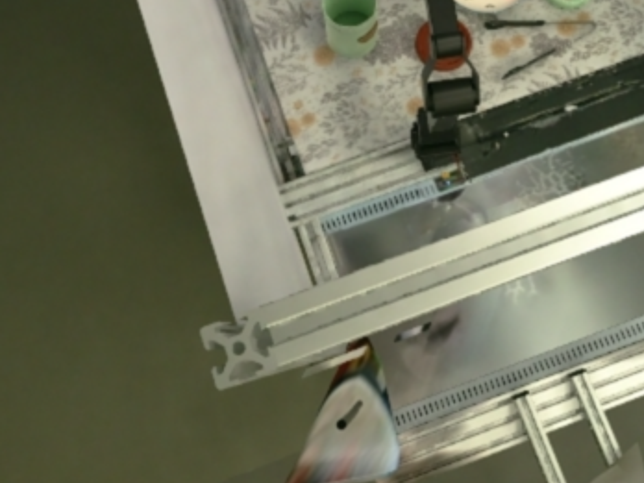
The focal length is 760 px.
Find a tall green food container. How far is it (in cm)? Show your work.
Location: (343, 13)
Endpoints: (324, 18), (377, 18)
Apparent size = 377 - 324 = 53 px
Actual size ≈ 10.2 cm
Depth = focal length * actual size / apparent size = 760 * 10.2 / 53 = 146.3 cm
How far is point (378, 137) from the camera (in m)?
1.538
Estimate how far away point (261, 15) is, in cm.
161.3
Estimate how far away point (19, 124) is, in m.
2.368
